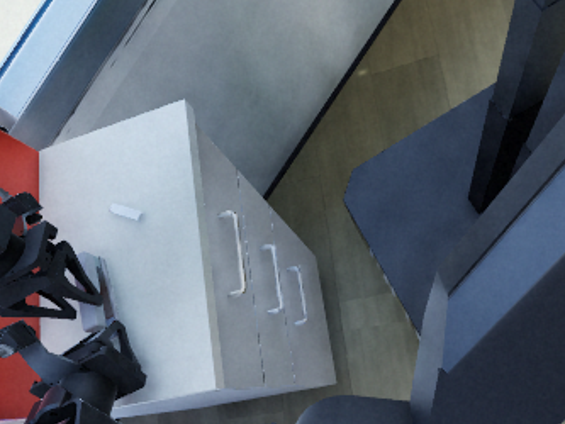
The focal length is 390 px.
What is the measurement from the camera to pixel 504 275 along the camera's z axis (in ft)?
0.571

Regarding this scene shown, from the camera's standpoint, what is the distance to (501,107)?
2.070 feet

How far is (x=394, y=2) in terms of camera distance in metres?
1.571

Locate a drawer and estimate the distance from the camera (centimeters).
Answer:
[307,362], 84.3 centimeters

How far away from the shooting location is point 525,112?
0.624 m

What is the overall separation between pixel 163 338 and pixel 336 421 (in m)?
0.303

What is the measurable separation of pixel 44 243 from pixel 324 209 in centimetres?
100.1

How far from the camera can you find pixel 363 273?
1216 millimetres

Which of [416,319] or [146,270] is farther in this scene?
[416,319]

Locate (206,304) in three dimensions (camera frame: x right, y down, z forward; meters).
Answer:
(-0.091, 0.124, 0.491)

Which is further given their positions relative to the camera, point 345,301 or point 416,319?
point 345,301

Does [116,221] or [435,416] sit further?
[116,221]

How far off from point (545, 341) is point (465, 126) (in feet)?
3.149

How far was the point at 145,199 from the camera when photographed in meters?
0.590

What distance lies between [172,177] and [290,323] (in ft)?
1.293

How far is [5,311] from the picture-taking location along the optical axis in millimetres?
441

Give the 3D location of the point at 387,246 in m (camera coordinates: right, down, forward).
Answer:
(0.271, 0.101, 0.965)

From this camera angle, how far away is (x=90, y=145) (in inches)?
26.16
